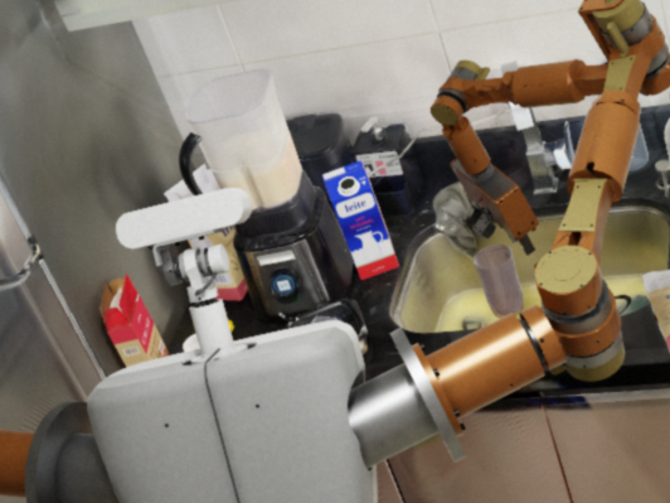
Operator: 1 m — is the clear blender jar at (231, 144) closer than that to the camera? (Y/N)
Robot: N
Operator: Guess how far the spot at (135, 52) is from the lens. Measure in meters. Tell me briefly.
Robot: Estimated at 2.48 m.
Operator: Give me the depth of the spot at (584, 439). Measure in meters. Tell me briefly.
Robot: 2.13 m, roughly.
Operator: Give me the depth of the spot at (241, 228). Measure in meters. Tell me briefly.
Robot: 2.30 m or so.
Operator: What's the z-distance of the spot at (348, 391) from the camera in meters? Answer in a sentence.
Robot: The spot at (348, 391) sits about 1.51 m away.
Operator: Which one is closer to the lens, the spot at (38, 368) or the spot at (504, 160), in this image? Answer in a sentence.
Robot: The closer one is the spot at (38, 368).
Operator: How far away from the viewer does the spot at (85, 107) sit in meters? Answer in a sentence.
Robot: The camera is 2.30 m from the spot at (85, 107).
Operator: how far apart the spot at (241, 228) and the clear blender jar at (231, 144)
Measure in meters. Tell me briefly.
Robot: About 0.18 m.
